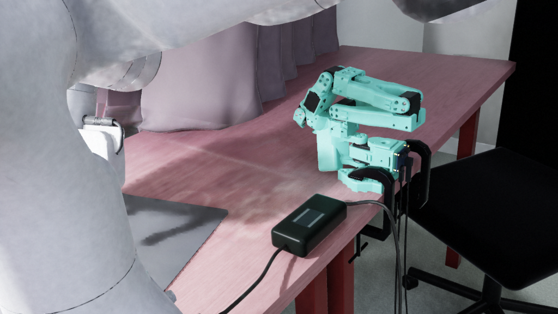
**What's the range from the camera to the dark gray cable located at [395, 234] (centimeters)? Round it.**
73 cm

**Is the spot at [364, 2] more than 300 cm from where the picture was taken?**
no

**Is the spot at [377, 285] in excess of 200 cm from the lens?**
no

**What is the true 3D distance from the dark gray cable located at [395, 234] to the spot at [377, 285] (centimeters)? Round it.**
98 cm

**depth from camera for the spot at [149, 157]
Give it in centimeters. Round it.**
94 cm

**What's the depth to the spot at [308, 306] (centimeters)? Round it.**
83 cm

**Which one's nearer, the spot at [555, 66] or the spot at [481, 272]?**
the spot at [555, 66]

